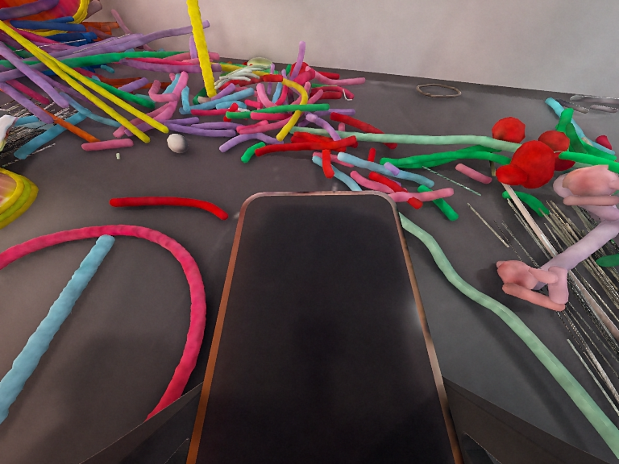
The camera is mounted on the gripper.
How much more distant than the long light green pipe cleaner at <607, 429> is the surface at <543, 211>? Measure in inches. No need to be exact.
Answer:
3
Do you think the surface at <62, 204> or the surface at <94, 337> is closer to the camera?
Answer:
surface at <94, 337>
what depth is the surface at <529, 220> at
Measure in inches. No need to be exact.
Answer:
6
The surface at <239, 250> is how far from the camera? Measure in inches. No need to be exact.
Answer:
3
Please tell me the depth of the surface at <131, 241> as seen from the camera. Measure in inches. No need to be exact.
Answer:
6
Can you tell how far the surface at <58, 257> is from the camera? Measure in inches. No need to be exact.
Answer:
5
